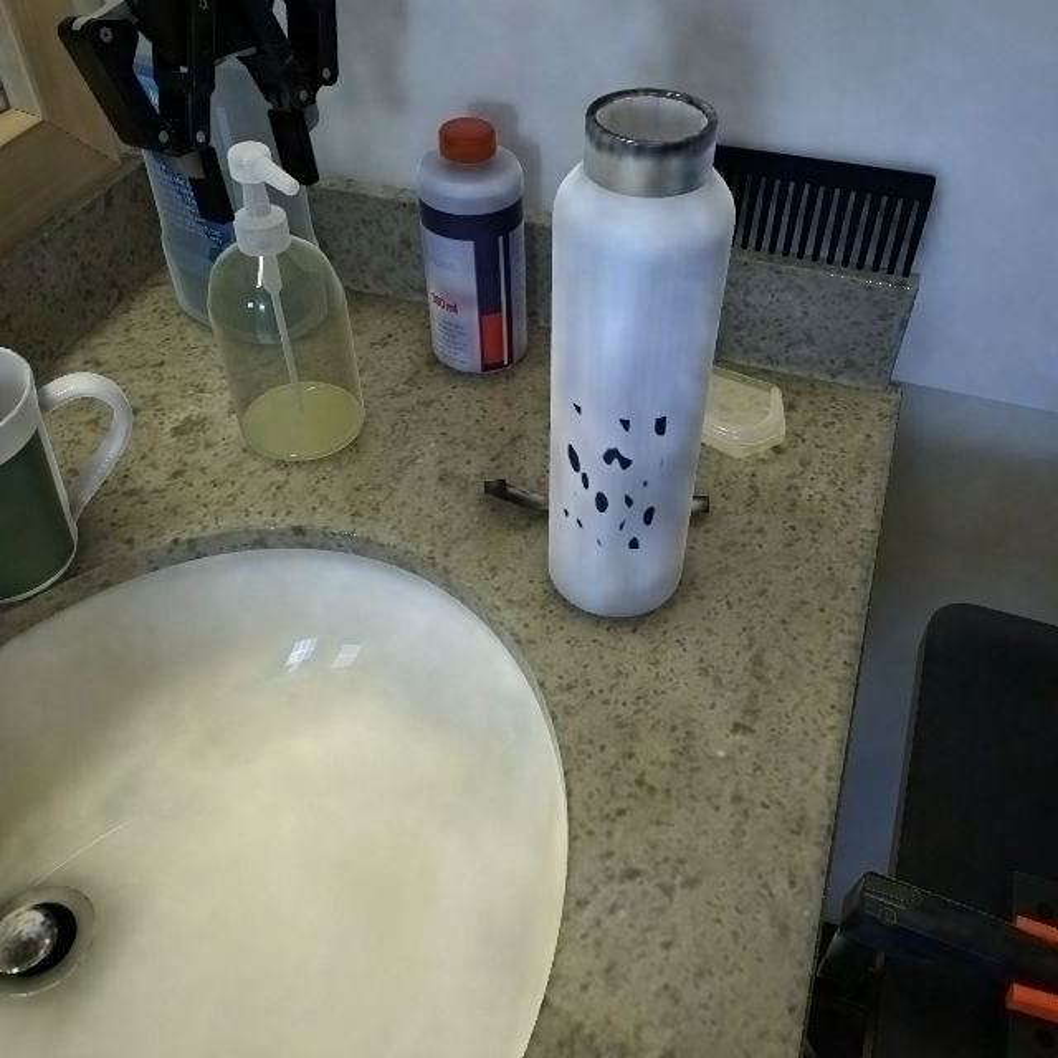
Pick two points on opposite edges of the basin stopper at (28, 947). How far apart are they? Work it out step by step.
Real size ≈ 3.5 cm
Edge pixels: (28, 905), (28, 970)
Size in pixels = 970 - 905 = 65 px
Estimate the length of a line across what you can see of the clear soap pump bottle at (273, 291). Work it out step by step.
Real size ≈ 18.2 cm
Edge pixels: (236, 143), (315, 459)
Size in pixels = √((315 - 236)² + (459 - 143)²) = 326 px
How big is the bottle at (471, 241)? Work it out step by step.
Real size ≈ 13.7 cm
Edge pixels: (469, 164), (475, 373)
Size in pixels = √((475 - 469)² + (373 - 164)²) = 209 px
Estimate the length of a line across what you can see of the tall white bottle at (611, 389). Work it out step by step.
Real size ≈ 6.9 cm
Edge pixels: (550, 386), (707, 394)
Size in pixels = √((707 - 550)² + (394 - 386)²) = 157 px
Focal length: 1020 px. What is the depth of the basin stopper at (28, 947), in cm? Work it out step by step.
Depth = focal length · real size / size in pixels = 1020 · 3.5 / 65 = 54.9 cm
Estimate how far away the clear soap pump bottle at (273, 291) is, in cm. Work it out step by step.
Depth = focal length · real size / size in pixels = 1020 · 18.2 / 326 = 56.9 cm
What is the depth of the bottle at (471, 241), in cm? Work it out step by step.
Depth = focal length · real size / size in pixels = 1020 · 13.7 / 209 = 66.9 cm
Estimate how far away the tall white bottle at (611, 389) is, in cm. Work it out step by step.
Depth = focal length · real size / size in pixels = 1020 · 6.9 / 157 = 44.8 cm
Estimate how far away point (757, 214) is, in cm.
63.5
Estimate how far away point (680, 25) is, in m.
0.57
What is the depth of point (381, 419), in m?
0.65
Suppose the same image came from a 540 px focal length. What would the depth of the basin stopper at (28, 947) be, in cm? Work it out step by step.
Depth = focal length · real size / size in pixels = 540 · 3.5 / 65 = 29.1 cm
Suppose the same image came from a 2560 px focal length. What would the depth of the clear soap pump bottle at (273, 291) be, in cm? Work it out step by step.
Depth = focal length · real size / size in pixels = 2560 · 18.2 / 326 = 142.9 cm
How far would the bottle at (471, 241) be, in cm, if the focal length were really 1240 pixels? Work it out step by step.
Depth = focal length · real size / size in pixels = 1240 · 13.7 / 209 = 81.3 cm
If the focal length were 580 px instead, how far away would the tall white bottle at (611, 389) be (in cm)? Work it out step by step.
Depth = focal length · real size / size in pixels = 580 · 6.9 / 157 = 25.5 cm
